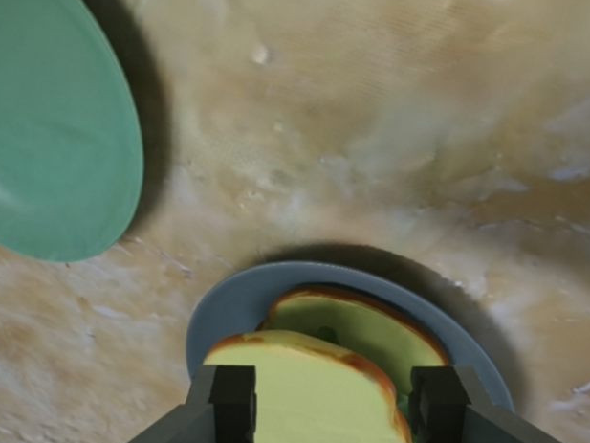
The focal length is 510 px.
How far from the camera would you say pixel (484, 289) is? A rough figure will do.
9 inches
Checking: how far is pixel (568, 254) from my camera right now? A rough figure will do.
8 inches
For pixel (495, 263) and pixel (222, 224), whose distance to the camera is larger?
Pixel (222, 224)
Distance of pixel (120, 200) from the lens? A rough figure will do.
11 inches
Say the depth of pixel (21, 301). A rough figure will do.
14 inches
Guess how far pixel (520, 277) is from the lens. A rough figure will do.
9 inches
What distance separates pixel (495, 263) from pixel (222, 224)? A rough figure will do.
5 inches
